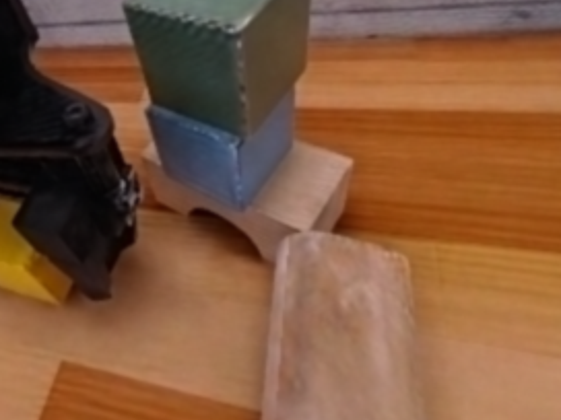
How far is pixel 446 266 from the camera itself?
0.488 ft

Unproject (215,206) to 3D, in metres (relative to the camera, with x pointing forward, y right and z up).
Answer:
(0.134, -0.024, 0.002)

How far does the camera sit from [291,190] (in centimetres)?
12.6

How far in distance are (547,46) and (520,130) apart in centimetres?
5.3

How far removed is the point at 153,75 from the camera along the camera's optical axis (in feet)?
0.30

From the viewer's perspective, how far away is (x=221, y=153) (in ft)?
0.33

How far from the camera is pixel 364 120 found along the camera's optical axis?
0.600 feet

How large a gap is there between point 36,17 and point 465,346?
244 mm

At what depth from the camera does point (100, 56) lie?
0.686ft

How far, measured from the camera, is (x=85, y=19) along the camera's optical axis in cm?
20.1

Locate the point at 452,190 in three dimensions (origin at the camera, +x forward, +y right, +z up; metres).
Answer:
(0.165, 0.051, 0.009)

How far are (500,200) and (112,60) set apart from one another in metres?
0.18

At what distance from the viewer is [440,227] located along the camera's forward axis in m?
0.16
